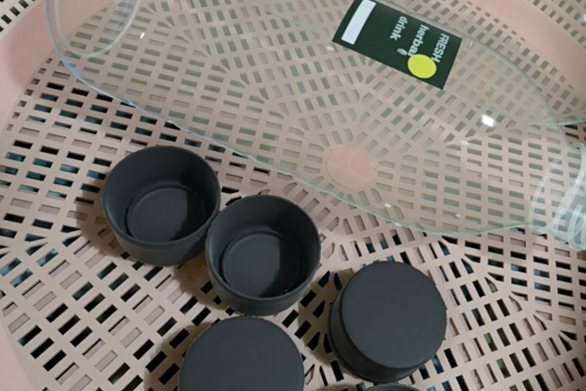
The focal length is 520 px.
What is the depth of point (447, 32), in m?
0.148
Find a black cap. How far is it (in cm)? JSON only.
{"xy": [148, 209], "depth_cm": 16.9}
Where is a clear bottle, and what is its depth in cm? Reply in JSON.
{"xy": [281, 58], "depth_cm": 13.8}
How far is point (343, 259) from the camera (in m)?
0.177
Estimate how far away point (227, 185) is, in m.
0.181
